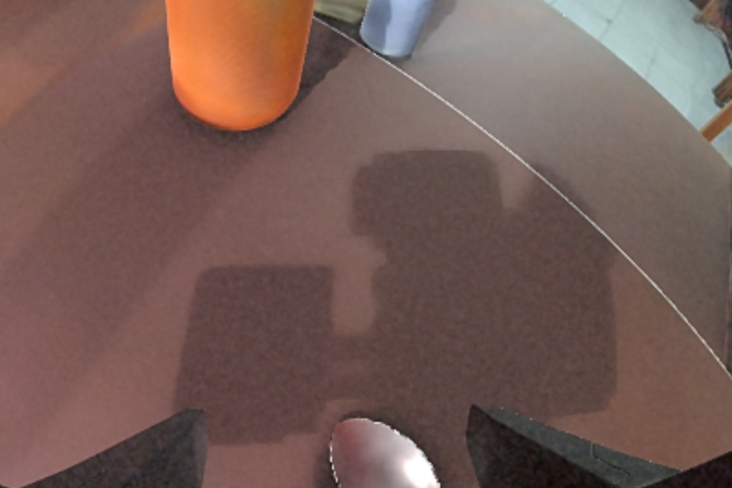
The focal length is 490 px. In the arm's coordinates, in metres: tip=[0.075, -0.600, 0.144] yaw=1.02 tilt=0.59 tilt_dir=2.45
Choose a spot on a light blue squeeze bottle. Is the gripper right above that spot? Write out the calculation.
Light blue squeeze bottle: pixel (395, 0)
Where the gripper would land: (302, 447)
Gap right in the picture ~ 0.068 m
Gap up in the picture ~ 0.291 m
Picture right, in the arm's axes = (cos(yaw), sin(yaw)) = (cos(1.02), sin(1.02)) = (0.523, 0.852)
Picture up, in the arm's axes = (-sin(yaw), cos(yaw)) = (-0.852, 0.523)
Move = gap right * picture right + gap up * picture up = 0.068 * (0.523, 0.852) + 0.291 * (-0.852, 0.523) = (-0.212, 0.210) m
Goal = tip + move = (0.075, -0.600) + (-0.212, 0.210) = (-0.137, -0.390) m
Distance to move = sqrt((-0.212)**2 + 0.210**2) = 0.298 m
Lined up (within 0.02 m)? 0.298 >= 0.02, so no
